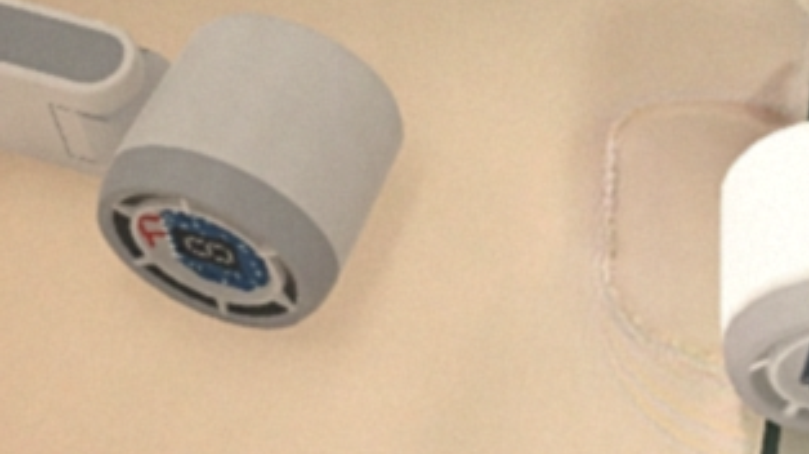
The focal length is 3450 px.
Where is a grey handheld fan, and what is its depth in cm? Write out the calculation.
Pixel: (271, 156)
Edge pixels: (185, 306), (205, 23)
Span in the image = sqrt((205 - 185)**2 + (306 - 23)**2) = 284 px
Physical span ~ 6.7 cm
Depth = focal length * physical span / span in the image = 3450 * 6.7 / 284 = 81.4 cm
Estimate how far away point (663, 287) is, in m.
0.82
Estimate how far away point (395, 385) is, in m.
0.81
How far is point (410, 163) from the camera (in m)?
0.84
